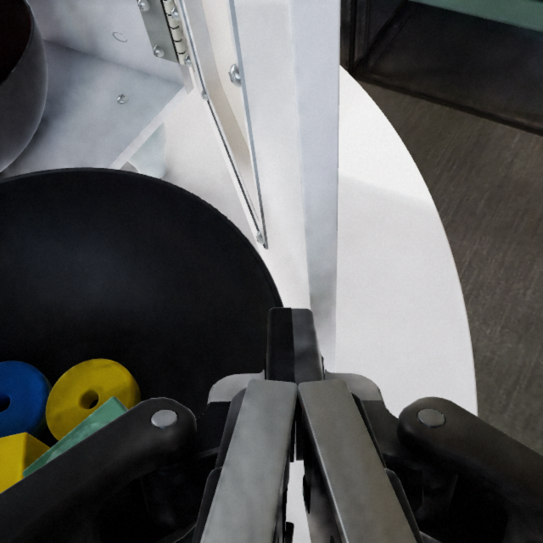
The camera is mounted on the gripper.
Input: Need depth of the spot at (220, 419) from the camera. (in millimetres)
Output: ~110 millimetres
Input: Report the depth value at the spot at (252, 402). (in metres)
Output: ~0.097 metres
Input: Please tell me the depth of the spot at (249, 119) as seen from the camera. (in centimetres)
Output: ~16.6 centimetres
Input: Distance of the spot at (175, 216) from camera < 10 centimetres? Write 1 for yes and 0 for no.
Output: 0
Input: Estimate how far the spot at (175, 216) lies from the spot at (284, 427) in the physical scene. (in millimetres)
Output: ~127 millimetres
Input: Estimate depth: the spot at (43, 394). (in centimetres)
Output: ~21.0 centimetres
